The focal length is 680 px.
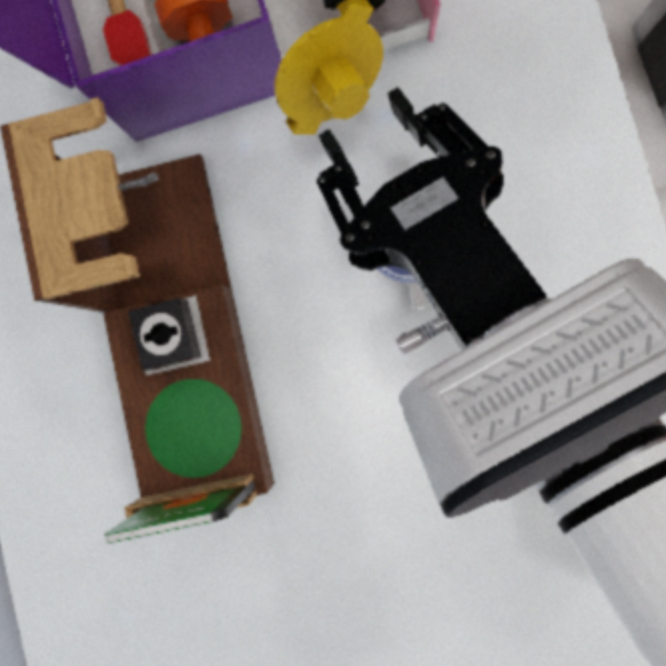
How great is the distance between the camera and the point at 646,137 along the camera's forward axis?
3.110 ft

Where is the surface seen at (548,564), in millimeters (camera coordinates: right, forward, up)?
(169, 546, -182)

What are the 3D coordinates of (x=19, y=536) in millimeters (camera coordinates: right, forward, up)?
(-267, 570, -173)

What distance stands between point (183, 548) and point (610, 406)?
1.468 feet

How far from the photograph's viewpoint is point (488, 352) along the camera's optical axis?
215 millimetres

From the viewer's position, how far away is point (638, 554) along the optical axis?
25.0cm

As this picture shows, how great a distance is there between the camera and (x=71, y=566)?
567 millimetres

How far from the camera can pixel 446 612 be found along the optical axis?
1.800ft

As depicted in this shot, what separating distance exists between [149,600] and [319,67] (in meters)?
0.44

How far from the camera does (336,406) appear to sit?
560 millimetres

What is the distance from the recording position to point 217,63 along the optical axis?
48.7cm

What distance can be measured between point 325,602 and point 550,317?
1.358ft

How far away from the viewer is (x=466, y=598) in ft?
1.80

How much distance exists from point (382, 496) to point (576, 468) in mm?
305
